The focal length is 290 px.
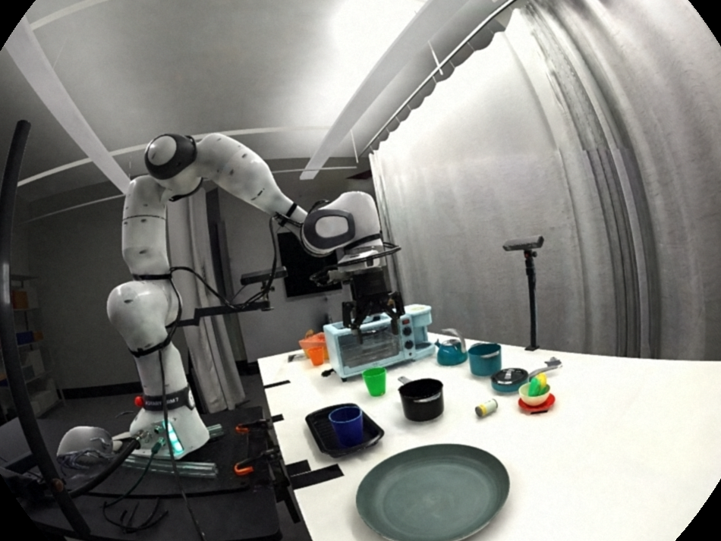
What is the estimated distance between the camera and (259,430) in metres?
0.691

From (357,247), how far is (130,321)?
491 mm

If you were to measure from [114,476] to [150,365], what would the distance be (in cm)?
32.1

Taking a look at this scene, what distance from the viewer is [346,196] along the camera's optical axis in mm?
624

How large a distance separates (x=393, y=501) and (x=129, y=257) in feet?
2.299

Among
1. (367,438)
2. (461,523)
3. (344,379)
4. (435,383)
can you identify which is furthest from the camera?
(344,379)

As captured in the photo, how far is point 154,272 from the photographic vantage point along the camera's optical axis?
0.540 metres

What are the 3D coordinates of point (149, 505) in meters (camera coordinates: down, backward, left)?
(0.465, -0.322, 0.412)

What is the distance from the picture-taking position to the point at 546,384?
1.849ft

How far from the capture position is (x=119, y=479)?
36.2 cm

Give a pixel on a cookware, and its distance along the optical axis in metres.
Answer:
(503, 376), 0.720 metres

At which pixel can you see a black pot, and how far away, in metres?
(426, 408), 0.633 metres

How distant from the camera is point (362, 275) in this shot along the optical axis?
2.066 ft

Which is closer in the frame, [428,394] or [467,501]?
[467,501]

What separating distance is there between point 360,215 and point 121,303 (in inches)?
20.63

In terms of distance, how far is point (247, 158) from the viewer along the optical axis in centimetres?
55.5

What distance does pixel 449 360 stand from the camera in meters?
0.979

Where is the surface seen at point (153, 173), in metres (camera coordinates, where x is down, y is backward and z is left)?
(-0.197, -0.466, 0.428)

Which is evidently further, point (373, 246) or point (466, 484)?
point (373, 246)

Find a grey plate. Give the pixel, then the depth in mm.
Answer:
[414,495], 383 mm

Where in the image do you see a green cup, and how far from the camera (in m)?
(370, 377), 0.843 m
